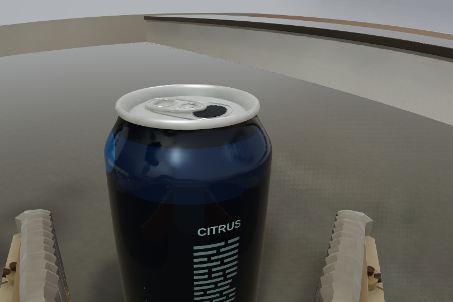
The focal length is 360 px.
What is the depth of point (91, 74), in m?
0.862
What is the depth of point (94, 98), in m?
0.637
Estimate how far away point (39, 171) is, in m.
0.349
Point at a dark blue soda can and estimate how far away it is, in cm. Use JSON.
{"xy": [163, 210], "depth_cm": 11.5}
